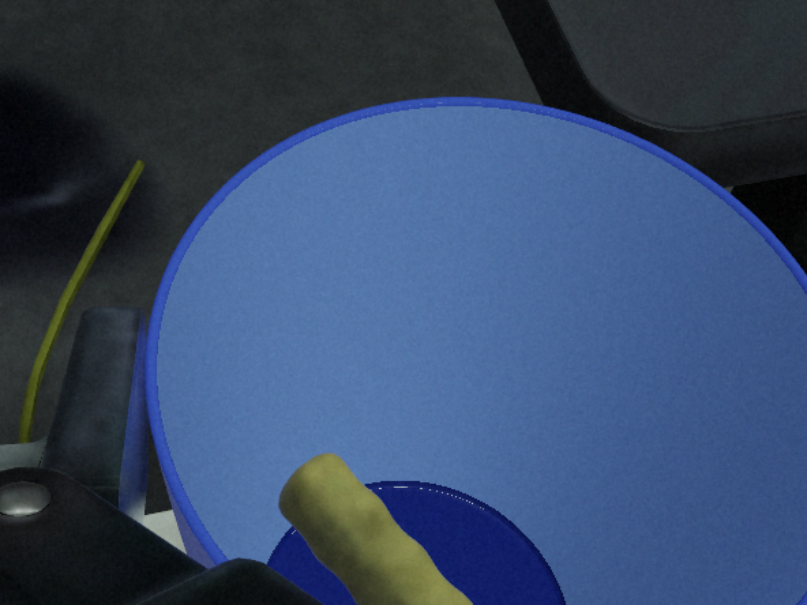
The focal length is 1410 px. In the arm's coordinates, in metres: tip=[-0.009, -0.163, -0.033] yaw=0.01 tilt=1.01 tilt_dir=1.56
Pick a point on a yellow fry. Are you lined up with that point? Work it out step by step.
Yellow fry: pixel (401, 575)
Where the gripper would land if it went straight down: (429, 553)
Error right in the image ≈ -0.008 m
Error up in the image ≈ -0.011 m
Image right, in the arm's axes = (cos(yaw), sin(yaw)) = (cos(0.01), sin(0.01)) = (1.000, 0.010)
Image up, in the arm's axes = (-sin(yaw), cos(yaw)) = (-0.010, 1.000)
Move = error right · image right + error up · image up = -0.008 · (1.000, 0.010) + (-0.011) · (-0.010, 1.000) = (-0.008, -0.011) m
Target = tip + move = (-0.009, -0.163) + (-0.008, -0.011) = (-0.017, -0.174) m
Distance to move = √((-0.008)² + (-0.011)²) = 0.014 m
Lined up (within 0.02 m)? 0.014 < 0.02, so yes
